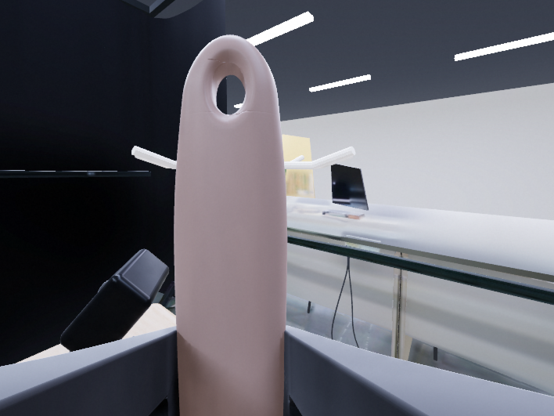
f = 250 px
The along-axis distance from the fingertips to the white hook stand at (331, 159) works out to 3.5 cm.
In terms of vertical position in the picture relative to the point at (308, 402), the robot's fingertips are further up.
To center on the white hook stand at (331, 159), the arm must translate right.
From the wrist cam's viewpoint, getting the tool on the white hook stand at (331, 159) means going up.
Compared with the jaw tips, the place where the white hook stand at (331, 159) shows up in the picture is higher.
